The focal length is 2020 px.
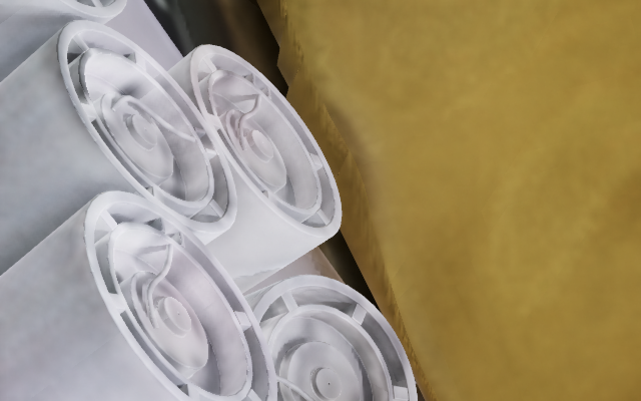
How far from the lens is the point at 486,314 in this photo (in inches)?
22.52

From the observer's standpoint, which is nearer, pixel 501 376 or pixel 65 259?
pixel 65 259

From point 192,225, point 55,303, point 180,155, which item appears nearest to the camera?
point 55,303

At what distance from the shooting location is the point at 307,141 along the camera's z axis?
1.638 feet

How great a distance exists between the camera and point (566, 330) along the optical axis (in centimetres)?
56.7

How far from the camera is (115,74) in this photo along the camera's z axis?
0.44 meters

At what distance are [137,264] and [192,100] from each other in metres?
0.07

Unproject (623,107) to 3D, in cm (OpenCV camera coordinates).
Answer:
(8.2, -2.5, 54.4)

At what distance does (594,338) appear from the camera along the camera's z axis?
56.7cm

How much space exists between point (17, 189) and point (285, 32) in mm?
203

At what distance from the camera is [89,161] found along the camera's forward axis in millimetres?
403

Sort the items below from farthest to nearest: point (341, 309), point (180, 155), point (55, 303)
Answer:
point (341, 309) > point (180, 155) > point (55, 303)

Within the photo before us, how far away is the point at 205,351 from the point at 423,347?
184 mm

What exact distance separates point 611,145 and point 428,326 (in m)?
0.07

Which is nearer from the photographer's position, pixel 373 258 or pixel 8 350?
pixel 8 350

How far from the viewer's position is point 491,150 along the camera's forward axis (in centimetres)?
56.4

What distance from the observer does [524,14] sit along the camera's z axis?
21.57 inches

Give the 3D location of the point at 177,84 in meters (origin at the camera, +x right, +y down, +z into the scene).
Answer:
(-0.032, -0.026, 0.452)

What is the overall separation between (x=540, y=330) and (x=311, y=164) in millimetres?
110

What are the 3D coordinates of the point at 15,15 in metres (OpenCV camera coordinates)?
(-0.065, -0.039, 0.432)

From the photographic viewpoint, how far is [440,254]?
1.878 feet

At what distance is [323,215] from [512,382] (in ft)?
0.39

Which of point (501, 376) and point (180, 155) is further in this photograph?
point (501, 376)
